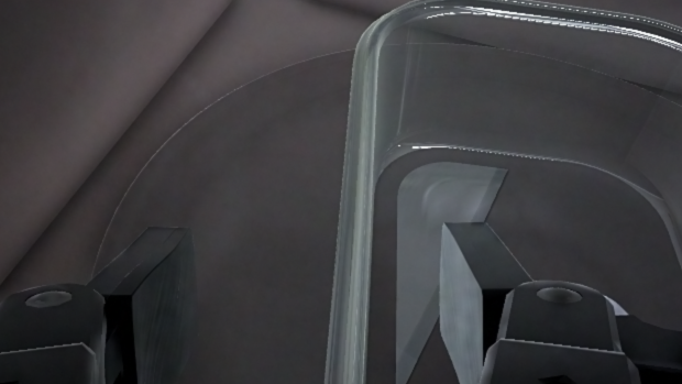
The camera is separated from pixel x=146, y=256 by 10.5 centimeters.
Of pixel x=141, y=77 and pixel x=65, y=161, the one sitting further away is pixel x=141, y=77.
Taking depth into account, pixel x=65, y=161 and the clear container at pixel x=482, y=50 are 14.7 centimeters apart.
